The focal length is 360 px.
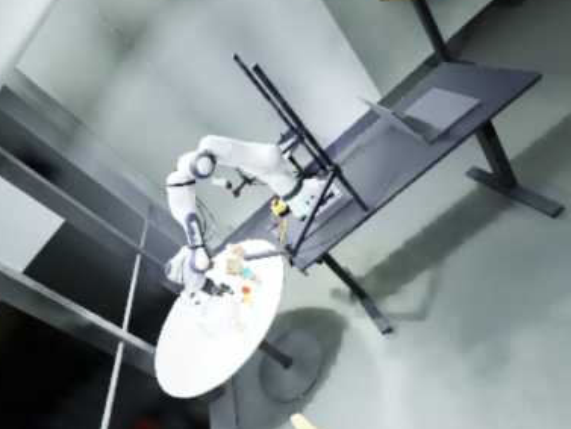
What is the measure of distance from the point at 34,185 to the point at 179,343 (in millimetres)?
1658

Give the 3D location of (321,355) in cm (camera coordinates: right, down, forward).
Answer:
(21.3, 89.8, 217.8)

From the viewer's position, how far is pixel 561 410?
1371mm

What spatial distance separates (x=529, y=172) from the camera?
2.22 meters

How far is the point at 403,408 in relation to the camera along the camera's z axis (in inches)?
66.37

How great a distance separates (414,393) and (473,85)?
1.42 metres

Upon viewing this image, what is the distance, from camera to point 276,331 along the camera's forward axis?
8.503ft

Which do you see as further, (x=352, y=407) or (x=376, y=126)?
(x=376, y=126)

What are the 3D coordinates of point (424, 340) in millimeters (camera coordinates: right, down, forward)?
(704, 666, 1870)

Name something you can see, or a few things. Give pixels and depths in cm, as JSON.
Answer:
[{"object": "laptop", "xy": [427, 126], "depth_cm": 172.3}]

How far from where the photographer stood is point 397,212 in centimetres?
265.0

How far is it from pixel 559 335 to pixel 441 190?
1.18 meters

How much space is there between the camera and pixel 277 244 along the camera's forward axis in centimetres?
337.0

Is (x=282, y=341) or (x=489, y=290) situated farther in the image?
(x=282, y=341)

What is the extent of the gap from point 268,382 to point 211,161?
1590 mm

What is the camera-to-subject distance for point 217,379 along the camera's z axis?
5.015 ft

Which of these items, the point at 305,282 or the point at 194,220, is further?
the point at 305,282

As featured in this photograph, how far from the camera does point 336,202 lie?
70.11 inches
